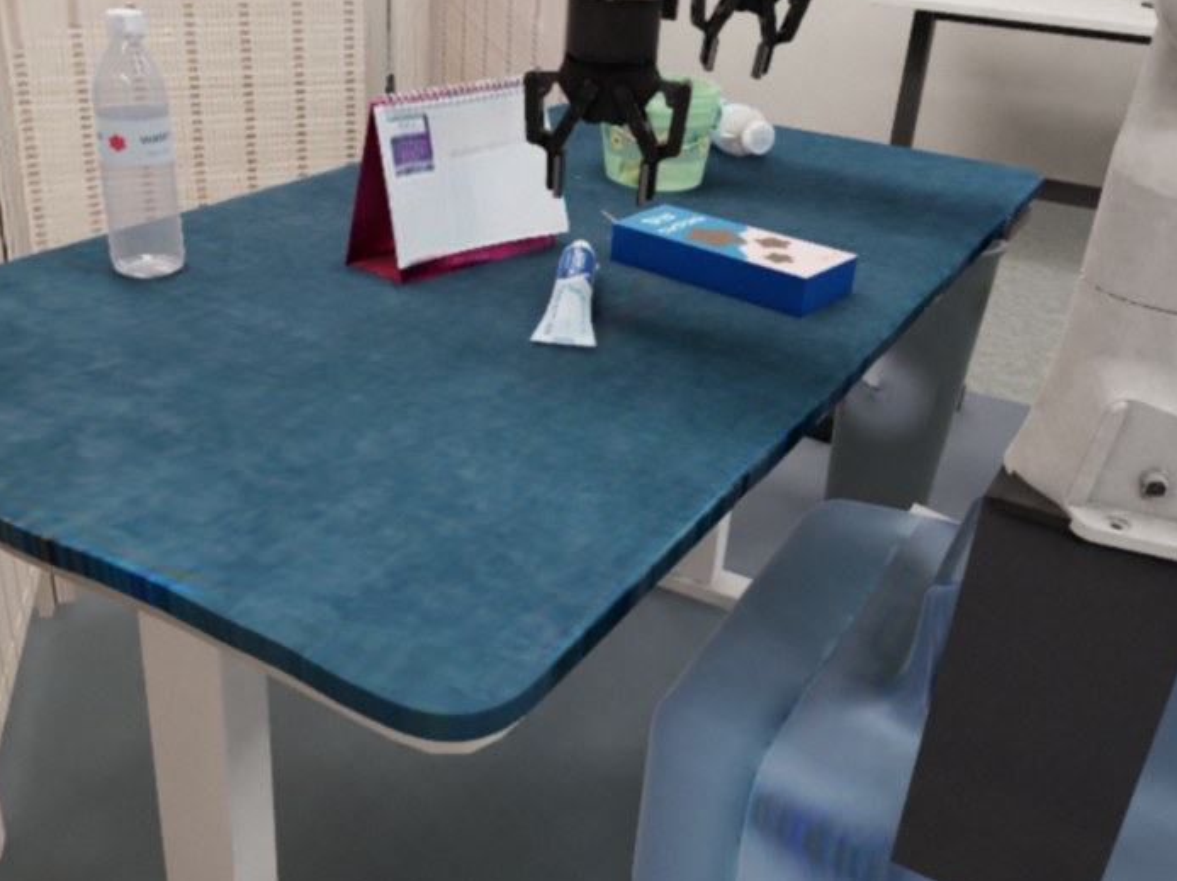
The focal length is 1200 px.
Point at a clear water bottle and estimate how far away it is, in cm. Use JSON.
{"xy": [150, 233], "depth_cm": 104.3}
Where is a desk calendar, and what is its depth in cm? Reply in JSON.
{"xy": [469, 172], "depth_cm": 111.7}
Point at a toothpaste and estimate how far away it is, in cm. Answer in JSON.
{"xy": [573, 303], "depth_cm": 101.9}
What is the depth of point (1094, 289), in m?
0.744
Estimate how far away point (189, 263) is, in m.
1.106
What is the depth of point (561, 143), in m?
0.995
